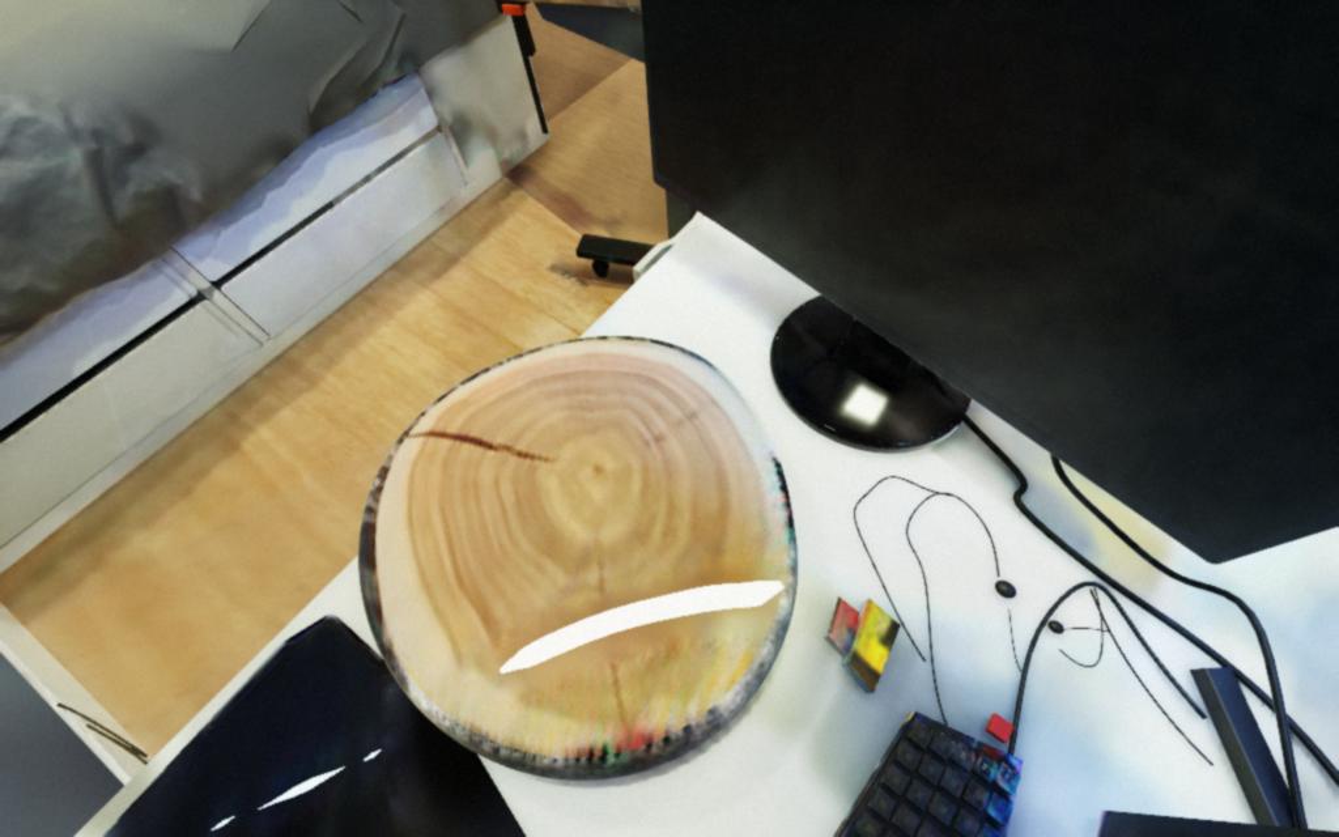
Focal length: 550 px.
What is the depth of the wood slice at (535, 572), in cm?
42.2
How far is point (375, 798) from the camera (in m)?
0.412
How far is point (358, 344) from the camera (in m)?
1.585
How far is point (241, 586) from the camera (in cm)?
125.1
